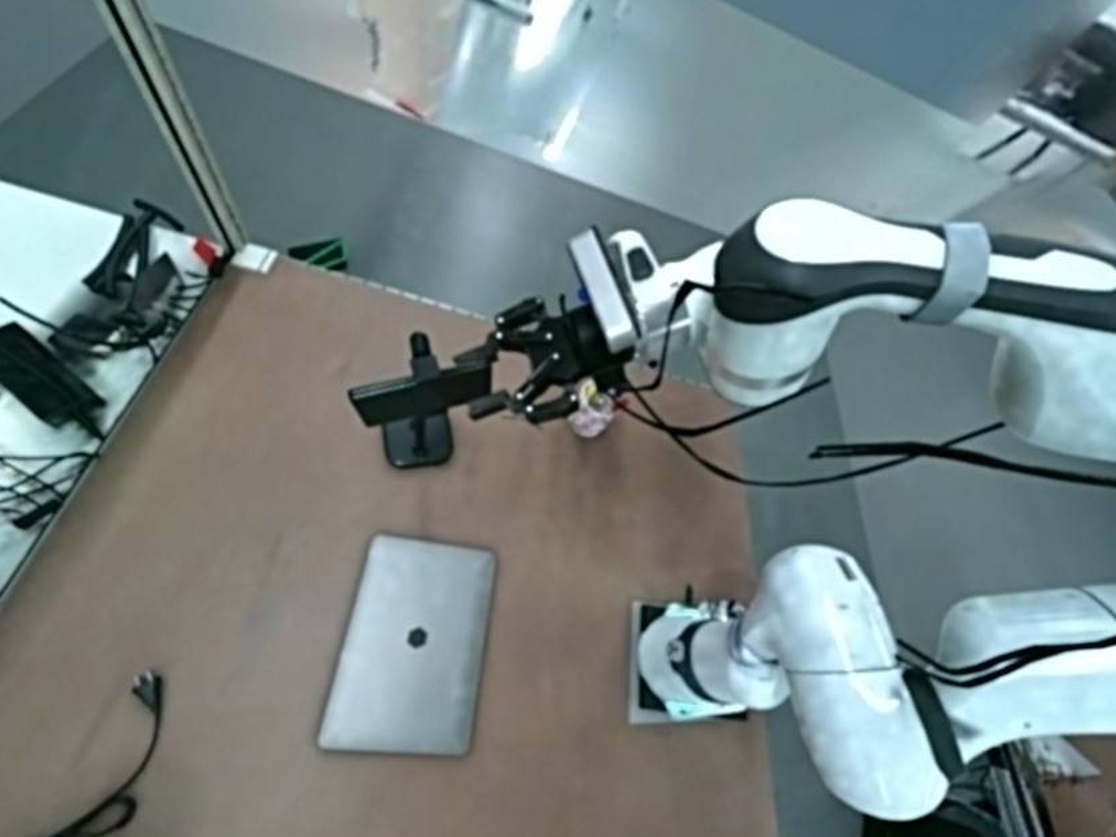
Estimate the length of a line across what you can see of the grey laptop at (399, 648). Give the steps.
Real size: about 21.2 cm
Edge pixels: (345, 640), (481, 660)
Size in pixels = sqrt((481 - 345)^2 + (660 - 640)^2) = 137 px
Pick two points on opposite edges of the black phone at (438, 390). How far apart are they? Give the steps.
Real size: about 15.4 cm
Edge pixels: (354, 409), (491, 379)
Size in pixels = sqrt((491 - 354)^2 + (409 - 379)^2) = 140 px
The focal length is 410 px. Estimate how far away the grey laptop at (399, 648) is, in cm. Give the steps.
Depth = focal length * real size / size in pixels = 410 * 21.2 / 137 = 63.4 cm
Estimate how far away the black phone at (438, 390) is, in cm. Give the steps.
Depth = focal length * real size / size in pixels = 410 * 15.4 / 140 = 45.1 cm
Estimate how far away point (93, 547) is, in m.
0.60
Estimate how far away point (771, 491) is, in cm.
191.8
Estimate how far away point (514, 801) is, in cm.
61.3
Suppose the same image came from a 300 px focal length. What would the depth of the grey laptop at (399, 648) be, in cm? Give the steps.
Depth = focal length * real size / size in pixels = 300 * 21.2 / 137 = 46.4 cm
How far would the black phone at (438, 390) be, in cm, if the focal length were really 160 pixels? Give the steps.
Depth = focal length * real size / size in pixels = 160 * 15.4 / 140 = 17.6 cm
